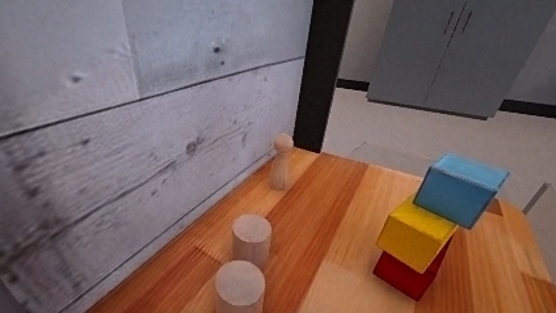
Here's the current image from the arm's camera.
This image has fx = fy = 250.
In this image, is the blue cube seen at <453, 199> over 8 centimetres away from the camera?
Yes
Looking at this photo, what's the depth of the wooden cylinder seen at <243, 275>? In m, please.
0.143
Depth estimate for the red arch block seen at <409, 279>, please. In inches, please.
7.1
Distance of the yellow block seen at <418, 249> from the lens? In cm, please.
16.4
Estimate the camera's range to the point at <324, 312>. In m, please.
0.165
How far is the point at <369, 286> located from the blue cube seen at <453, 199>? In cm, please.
7.9
